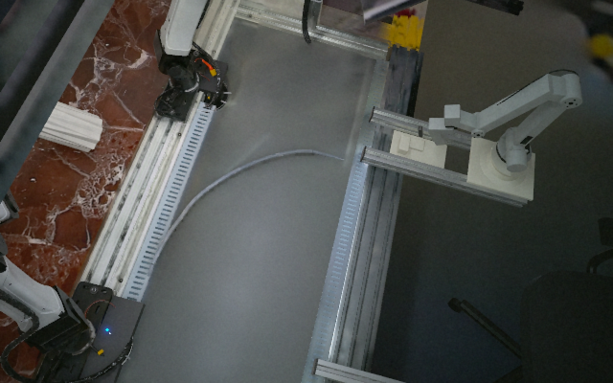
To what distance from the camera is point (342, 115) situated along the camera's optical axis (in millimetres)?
1192

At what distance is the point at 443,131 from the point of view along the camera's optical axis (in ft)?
3.367

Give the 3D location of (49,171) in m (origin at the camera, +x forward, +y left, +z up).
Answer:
(1.025, 0.562, 0.043)

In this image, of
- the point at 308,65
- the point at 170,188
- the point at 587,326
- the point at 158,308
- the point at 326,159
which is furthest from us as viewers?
the point at 587,326

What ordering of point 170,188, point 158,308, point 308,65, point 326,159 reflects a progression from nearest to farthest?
point 158,308 < point 170,188 < point 326,159 < point 308,65

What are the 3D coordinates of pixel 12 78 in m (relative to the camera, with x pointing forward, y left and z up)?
(0.107, 0.067, 0.026)

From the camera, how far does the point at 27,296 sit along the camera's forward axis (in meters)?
0.673

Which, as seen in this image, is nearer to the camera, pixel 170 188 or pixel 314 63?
pixel 170 188

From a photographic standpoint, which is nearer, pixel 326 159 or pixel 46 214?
pixel 46 214

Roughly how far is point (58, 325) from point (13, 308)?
0.105 m

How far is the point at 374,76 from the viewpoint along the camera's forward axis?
124.7 centimetres

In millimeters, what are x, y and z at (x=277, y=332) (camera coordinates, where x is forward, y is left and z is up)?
(964, 60, -290)

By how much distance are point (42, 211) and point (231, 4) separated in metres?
0.713

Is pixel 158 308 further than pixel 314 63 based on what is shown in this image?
No

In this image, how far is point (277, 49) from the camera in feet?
4.089

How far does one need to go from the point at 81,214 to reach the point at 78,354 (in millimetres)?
288

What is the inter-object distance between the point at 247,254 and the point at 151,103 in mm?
435

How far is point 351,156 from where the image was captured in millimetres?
1149

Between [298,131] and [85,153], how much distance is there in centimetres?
49.1

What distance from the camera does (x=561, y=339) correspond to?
132.2 centimetres

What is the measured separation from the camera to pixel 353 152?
115.4 cm

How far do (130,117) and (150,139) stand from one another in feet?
0.235

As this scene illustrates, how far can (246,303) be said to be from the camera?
979mm
